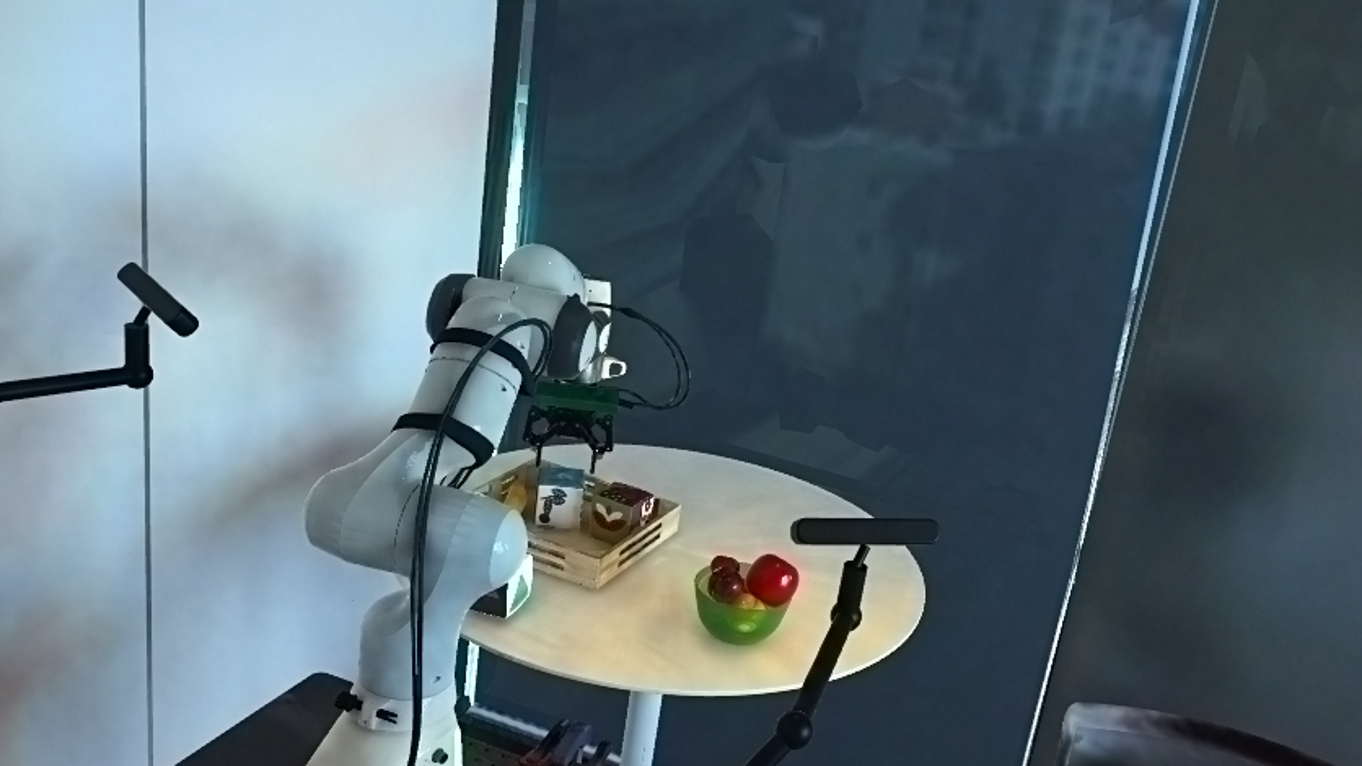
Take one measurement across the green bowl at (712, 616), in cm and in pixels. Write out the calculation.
Real span ≈ 13.3 cm
Edge pixels: (695, 595), (777, 628)
Span in pixels = √((777 - 695)² + (628 - 595)²) = 88 px
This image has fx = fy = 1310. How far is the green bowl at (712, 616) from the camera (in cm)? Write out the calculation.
Depth = focal length · real span / span in pixels = 1310 · 13.3 / 88 = 198.0 cm
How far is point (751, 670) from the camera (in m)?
1.95
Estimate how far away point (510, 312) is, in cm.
158.7
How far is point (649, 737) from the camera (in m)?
2.39
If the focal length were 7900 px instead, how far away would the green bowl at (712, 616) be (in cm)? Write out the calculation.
Depth = focal length · real span / span in pixels = 7900 · 13.3 / 88 = 1194.0 cm
